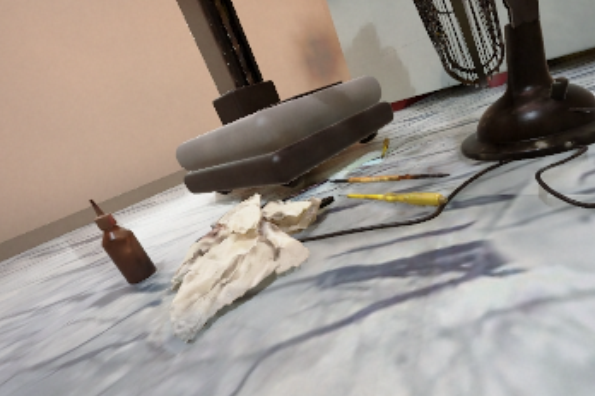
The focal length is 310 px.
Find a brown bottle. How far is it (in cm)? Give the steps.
Pixel: (122, 250)
Endpoints: (109, 227), (144, 279)
Apparent span = √((144 − 109)² + (279 − 227)²) = 63 px
Actual span ≈ 9.9 cm
Depth = focal length × actual span ÷ apparent span = 310 × 9.9 ÷ 63 = 48.7 cm
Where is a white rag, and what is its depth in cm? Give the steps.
Pixel: (245, 258)
Endpoints: (172, 301), (321, 199)
Apparent span = √((321 − 172)² + (301 − 199)²) = 181 px
Actual span ≈ 24.3 cm
Depth = focal length × actual span ÷ apparent span = 310 × 24.3 ÷ 181 = 41.6 cm
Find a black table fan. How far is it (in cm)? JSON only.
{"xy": [546, 115], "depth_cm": 42.8}
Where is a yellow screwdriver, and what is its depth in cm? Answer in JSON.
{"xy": [430, 202], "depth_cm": 38.6}
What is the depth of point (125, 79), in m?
1.601
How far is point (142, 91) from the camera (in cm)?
165.3
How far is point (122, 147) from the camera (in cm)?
160.4
